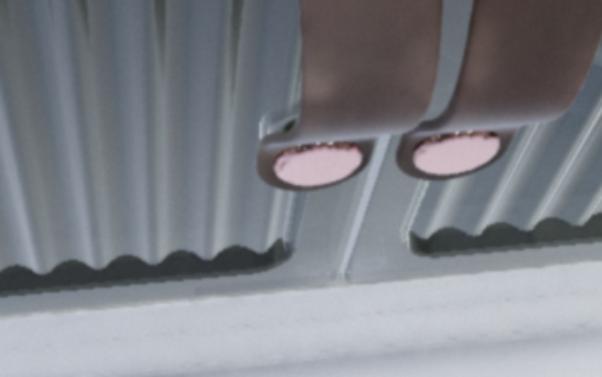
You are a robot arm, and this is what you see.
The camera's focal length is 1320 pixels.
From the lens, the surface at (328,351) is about 32.5 centimeters away.
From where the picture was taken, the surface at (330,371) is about 32.9 centimeters away.
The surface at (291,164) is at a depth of 22.5 centimeters.
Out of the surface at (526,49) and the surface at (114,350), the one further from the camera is the surface at (114,350).
